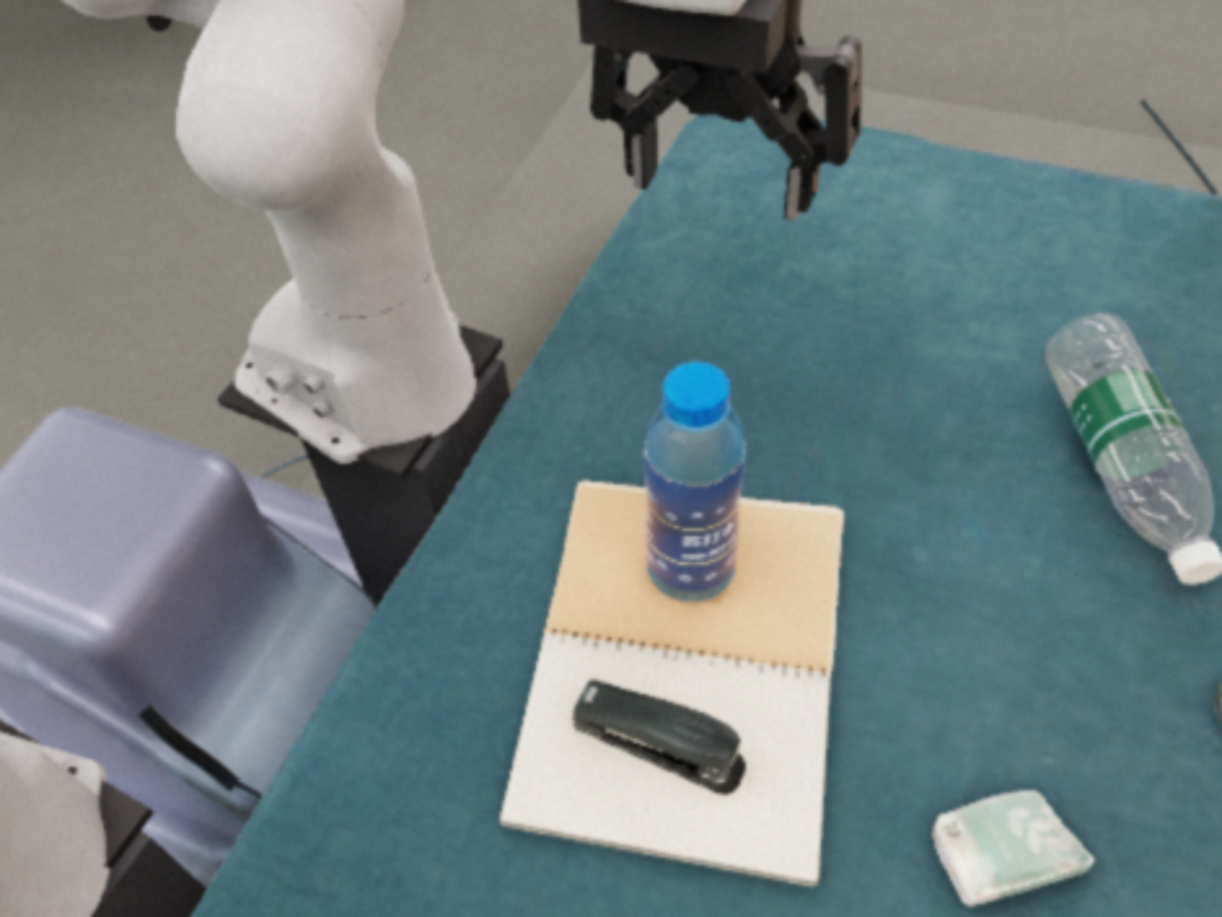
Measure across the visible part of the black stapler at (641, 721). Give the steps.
Physical size ≈ 12.2 cm
Edges: (580, 694), (745, 769)
Size in the image = √((745 - 580)² + (769 - 694)²) = 181 px
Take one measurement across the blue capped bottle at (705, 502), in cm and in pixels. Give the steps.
Physical size ≈ 6.2 cm
Edges: (647, 502), (740, 502)
Size in the image = 740 - 647 = 93 px
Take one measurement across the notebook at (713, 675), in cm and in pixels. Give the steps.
Physical size ≈ 20.8 cm
Edges: (543, 642), (828, 698)
Size in the image = √((828 - 543)² + (698 - 642)²) = 290 px
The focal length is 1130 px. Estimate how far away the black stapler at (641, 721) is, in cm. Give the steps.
Depth = focal length × physical size / size in the image = 1130 × 12.2 / 181 = 76.2 cm
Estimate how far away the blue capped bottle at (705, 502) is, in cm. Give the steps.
Depth = focal length × physical size / size in the image = 1130 × 6.2 / 93 = 75.3 cm
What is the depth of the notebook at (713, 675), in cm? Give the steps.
Depth = focal length × physical size / size in the image = 1130 × 20.8 / 290 = 81.0 cm
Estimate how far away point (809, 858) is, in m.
0.730
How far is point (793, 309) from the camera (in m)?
1.021
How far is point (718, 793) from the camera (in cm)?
76.0
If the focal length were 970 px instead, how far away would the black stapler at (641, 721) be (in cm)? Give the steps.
Depth = focal length × physical size / size in the image = 970 × 12.2 / 181 = 65.4 cm
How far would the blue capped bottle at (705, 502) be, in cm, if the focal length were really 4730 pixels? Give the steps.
Depth = focal length × physical size / size in the image = 4730 × 6.2 / 93 = 315.3 cm
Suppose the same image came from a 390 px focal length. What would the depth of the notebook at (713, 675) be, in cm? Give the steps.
Depth = focal length × physical size / size in the image = 390 × 20.8 / 290 = 28.0 cm
